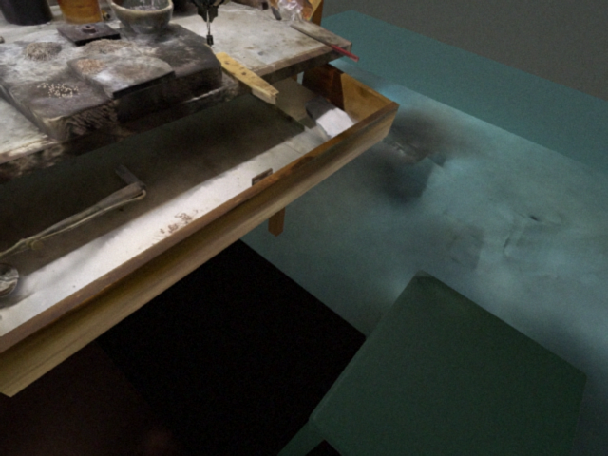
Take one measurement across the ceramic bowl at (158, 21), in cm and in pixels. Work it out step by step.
Actual size ~ 8.0 cm
Edge pixels: (117, 17), (170, 17)
Apparent size = 170 - 117 = 53 px
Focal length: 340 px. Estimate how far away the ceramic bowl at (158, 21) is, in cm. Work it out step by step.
Depth = focal length * actual size / apparent size = 340 * 8.0 / 53 = 51.3 cm
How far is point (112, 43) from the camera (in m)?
0.529
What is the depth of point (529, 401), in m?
0.584
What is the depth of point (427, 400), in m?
0.567
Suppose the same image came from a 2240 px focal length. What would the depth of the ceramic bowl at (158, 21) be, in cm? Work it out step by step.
Depth = focal length * actual size / apparent size = 2240 * 8.0 / 53 = 338.1 cm
